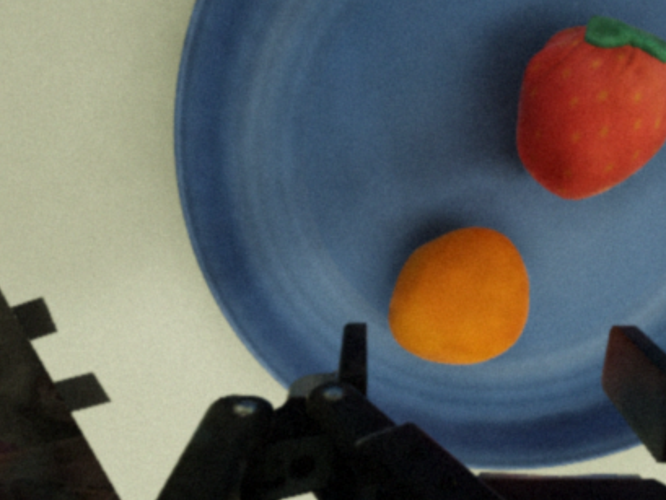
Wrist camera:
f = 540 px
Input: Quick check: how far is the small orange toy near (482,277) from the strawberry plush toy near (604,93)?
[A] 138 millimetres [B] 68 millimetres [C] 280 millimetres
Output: B
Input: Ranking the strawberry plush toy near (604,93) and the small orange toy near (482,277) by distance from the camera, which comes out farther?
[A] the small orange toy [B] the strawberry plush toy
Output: A
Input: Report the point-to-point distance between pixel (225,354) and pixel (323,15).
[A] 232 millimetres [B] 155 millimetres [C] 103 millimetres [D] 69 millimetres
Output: B
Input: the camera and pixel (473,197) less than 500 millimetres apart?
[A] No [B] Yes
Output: B
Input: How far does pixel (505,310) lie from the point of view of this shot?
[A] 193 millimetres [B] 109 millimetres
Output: A
